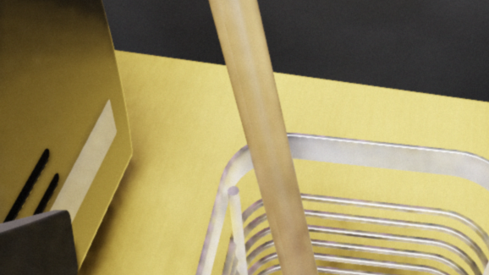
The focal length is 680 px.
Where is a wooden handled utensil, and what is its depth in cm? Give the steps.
Pixel: (271, 162)
Edges: (248, 146), (287, 137)
Span in pixels = sqrt((287 - 248)**2 + (146 - 137)**2) = 40 px
Real span ~ 1.0 cm
Depth = focal length * real span / span in pixels = 680 * 1.0 / 40 = 17.0 cm
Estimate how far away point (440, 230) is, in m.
0.203
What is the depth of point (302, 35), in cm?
53.3
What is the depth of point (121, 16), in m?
0.527
